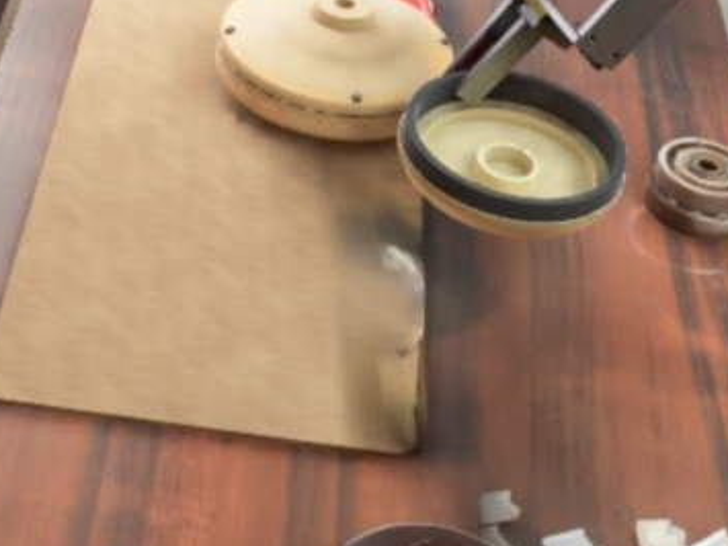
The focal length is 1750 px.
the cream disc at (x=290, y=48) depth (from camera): 1.30 meters
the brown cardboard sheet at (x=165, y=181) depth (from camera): 1.24 meters
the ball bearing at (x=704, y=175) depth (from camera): 1.30 meters
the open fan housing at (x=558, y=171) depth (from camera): 1.21 meters
